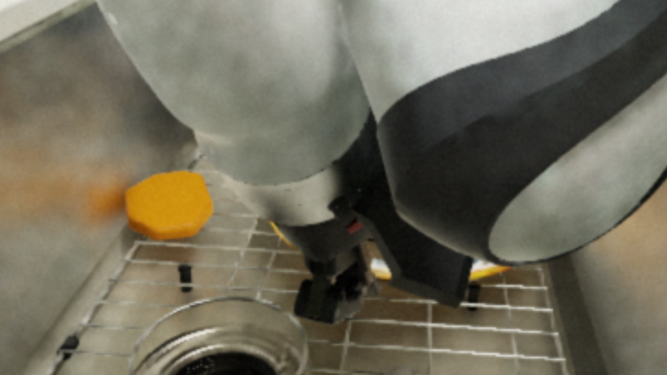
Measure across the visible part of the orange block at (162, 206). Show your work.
Real size ~ 7.3 cm
Opposite edges: (127, 212), (211, 199)
Apparent size = sqrt((211 - 127)**2 + (212 - 199)**2) = 85 px
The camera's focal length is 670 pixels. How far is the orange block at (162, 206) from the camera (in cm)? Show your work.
Depth = focal length * real size / apparent size = 670 * 7.3 / 85 = 57.5 cm
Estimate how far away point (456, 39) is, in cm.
20.5
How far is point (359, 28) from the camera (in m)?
0.244
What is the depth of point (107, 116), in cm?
58.1
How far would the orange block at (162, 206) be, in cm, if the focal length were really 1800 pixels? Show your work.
Depth = focal length * real size / apparent size = 1800 * 7.3 / 85 = 154.6 cm
